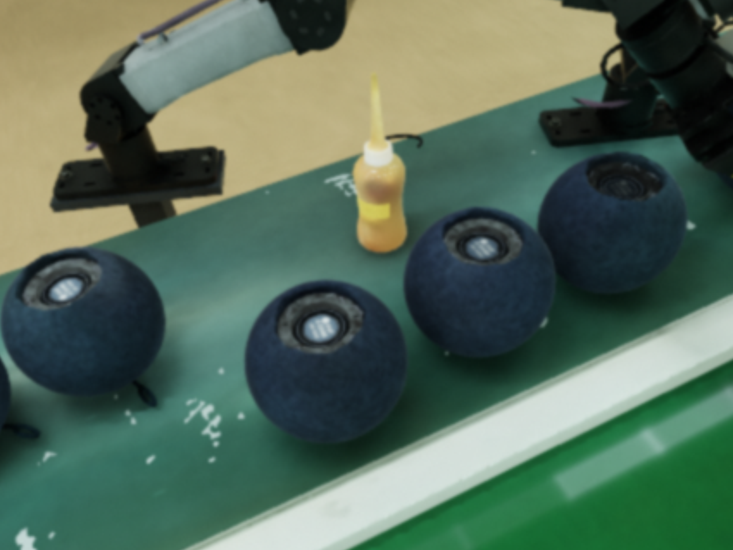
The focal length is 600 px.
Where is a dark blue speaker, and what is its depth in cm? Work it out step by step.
Location: (59, 340)
Edge pixels: (73, 396), (92, 246)
Span in the image = sqrt((92 - 73)^2 + (396 - 246)^2) = 151 px
True span ≈ 12.6 cm
Distance from the camera = focal length * true span / span in the image = 600 * 12.6 / 151 = 50.1 cm
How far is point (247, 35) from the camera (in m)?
0.570
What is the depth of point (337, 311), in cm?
46.5
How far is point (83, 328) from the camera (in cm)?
46.7
